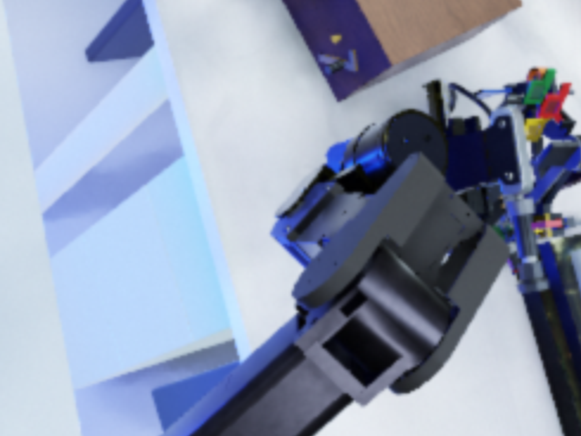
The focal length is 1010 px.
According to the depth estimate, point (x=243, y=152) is 0.924 meters from the camera.
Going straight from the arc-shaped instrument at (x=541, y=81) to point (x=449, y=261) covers 0.336 meters.
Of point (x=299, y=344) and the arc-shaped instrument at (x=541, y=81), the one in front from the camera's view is point (x=299, y=344).
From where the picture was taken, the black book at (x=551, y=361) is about 1.015 meters away.
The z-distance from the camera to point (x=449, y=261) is 0.619 meters.
